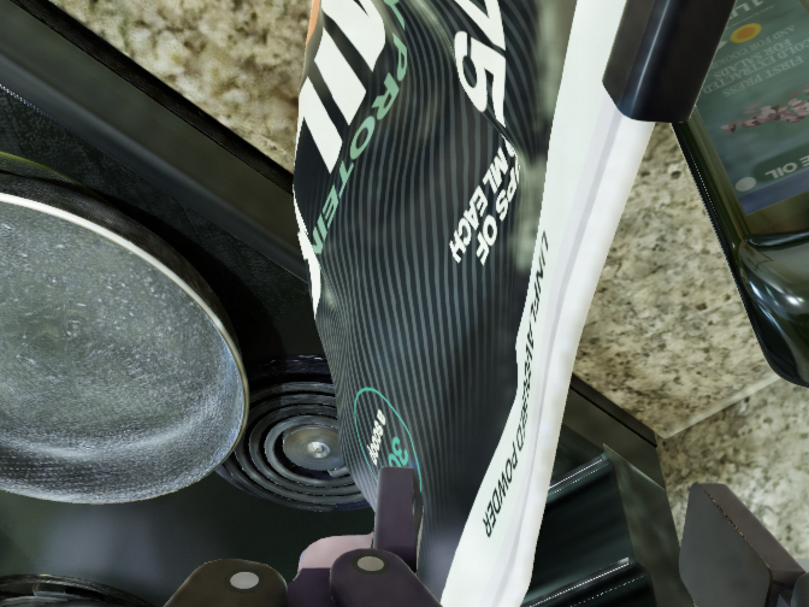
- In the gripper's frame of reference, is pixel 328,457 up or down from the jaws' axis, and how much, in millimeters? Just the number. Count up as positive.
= -162
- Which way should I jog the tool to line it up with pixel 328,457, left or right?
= left
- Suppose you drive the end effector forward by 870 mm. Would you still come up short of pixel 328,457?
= no
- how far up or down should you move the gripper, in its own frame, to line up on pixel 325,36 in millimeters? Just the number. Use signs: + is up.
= 114
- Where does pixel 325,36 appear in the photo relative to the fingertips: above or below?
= above
